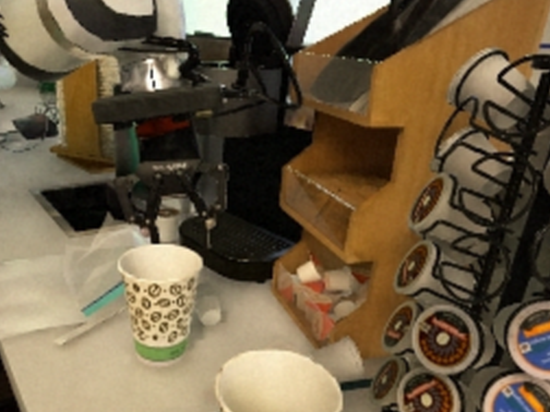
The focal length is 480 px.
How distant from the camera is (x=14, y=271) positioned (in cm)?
65.9

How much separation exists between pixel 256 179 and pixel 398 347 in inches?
17.49

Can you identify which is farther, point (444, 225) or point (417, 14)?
point (417, 14)

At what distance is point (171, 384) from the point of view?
1.590ft

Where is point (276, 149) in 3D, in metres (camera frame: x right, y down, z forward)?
(-0.002, -0.085, 0.756)

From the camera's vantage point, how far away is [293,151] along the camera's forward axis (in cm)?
73.2

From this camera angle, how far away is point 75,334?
53.6 cm

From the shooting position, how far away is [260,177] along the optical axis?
0.790m

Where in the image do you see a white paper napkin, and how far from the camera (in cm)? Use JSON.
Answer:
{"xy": [22, 282], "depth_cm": 63.4}

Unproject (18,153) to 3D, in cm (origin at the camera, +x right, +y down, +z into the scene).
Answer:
(-69.4, -14.1, 125.5)

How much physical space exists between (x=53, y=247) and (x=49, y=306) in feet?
0.623

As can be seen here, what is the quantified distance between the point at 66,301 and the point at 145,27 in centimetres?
35.3

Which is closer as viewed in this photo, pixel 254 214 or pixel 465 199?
pixel 465 199

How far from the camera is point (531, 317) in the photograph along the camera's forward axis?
0.323 m

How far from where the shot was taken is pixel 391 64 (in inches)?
17.54

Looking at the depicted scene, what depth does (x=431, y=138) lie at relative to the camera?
490 mm

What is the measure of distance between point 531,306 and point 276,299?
38.9 cm
